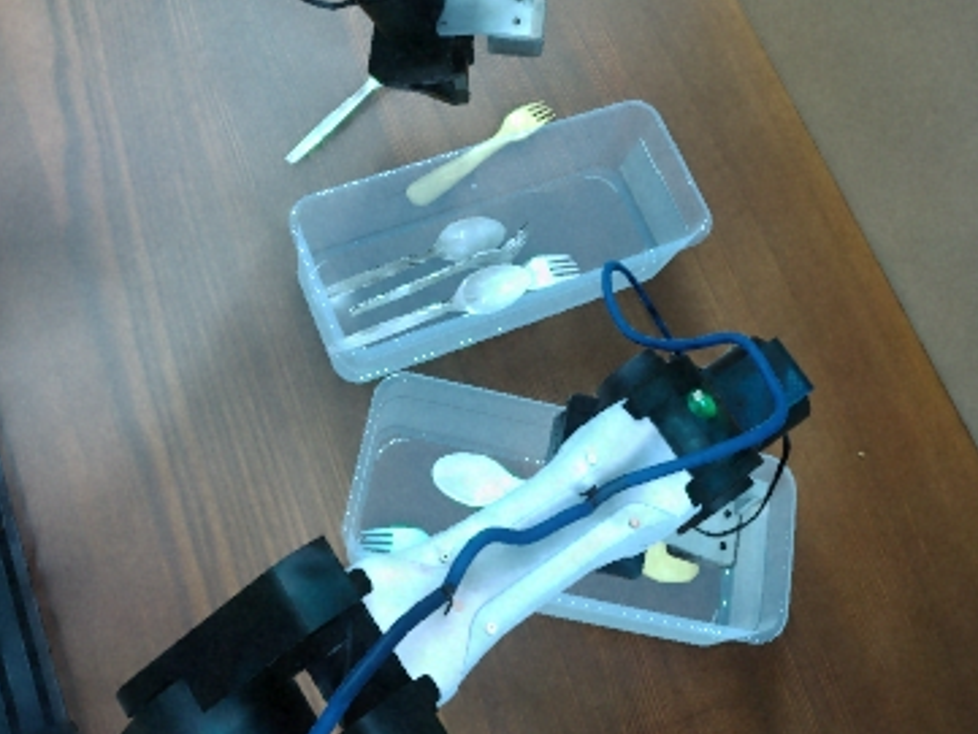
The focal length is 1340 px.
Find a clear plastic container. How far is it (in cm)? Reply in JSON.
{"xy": [629, 218], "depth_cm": 115.8}
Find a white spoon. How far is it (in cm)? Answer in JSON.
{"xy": [453, 242], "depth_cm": 109.3}
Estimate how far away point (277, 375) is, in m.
1.021
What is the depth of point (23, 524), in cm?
92.8
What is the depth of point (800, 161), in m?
1.233
